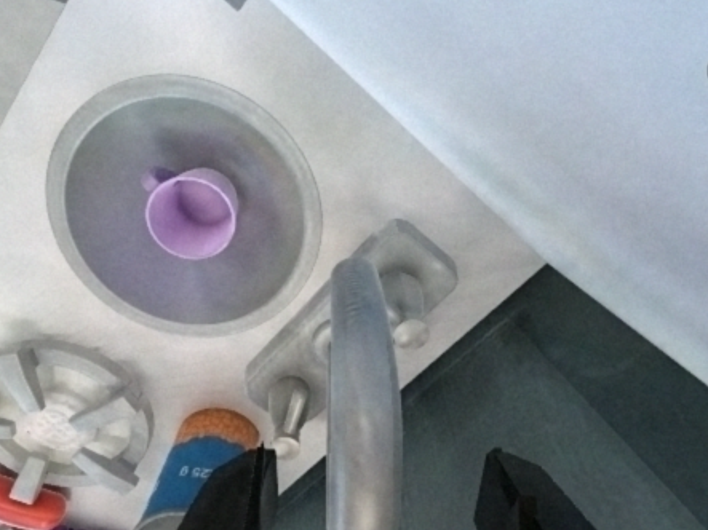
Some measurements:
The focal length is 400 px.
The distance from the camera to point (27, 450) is 29 cm.
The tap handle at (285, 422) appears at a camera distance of 23 cm.
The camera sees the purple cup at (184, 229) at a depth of 27 cm.
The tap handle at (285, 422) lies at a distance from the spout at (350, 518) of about 13 cm.
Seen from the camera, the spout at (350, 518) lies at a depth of 10 cm.
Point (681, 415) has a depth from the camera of 20 cm.
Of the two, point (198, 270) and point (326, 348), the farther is point (198, 270).
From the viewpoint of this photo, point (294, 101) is 21 cm away.
